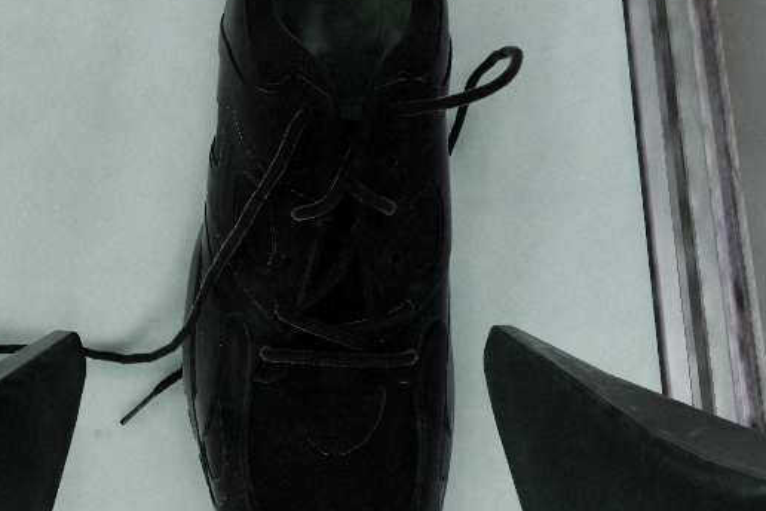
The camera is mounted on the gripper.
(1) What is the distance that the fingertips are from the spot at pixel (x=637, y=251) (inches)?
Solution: 8.6 in, roughly.
